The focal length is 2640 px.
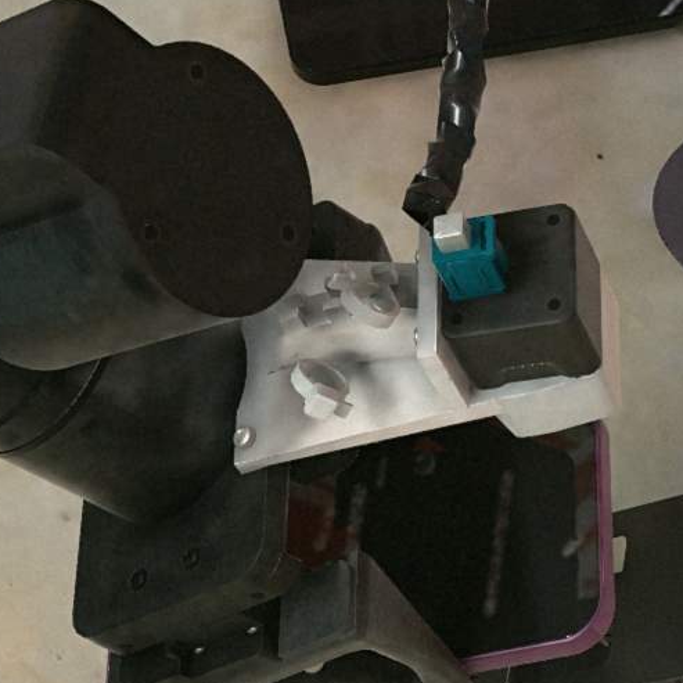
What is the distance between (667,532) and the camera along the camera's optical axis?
75.5 cm

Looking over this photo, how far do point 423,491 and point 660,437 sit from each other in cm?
18.2

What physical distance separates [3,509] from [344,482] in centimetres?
18.0

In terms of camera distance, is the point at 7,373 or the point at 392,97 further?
the point at 392,97

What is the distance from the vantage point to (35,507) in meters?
0.860

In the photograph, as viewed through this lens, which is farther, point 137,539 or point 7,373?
point 137,539

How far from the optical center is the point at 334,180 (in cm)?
91.9

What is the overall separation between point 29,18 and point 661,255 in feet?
1.377

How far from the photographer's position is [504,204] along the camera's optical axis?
91.3 centimetres

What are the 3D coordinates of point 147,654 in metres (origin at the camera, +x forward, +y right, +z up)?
(0.641, -0.047, -0.076)

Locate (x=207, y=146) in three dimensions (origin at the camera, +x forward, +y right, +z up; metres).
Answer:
(0.528, -0.027, 0.039)

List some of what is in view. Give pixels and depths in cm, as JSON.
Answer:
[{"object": "dark phone stand", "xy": [667, 676], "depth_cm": 72.8}]

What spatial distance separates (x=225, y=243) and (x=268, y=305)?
0.052 ft

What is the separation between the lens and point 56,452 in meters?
0.602

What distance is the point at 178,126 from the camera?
523 mm

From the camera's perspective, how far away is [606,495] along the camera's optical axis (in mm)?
683

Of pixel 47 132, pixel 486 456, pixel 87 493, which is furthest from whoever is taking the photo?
pixel 486 456

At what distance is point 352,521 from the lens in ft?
2.337
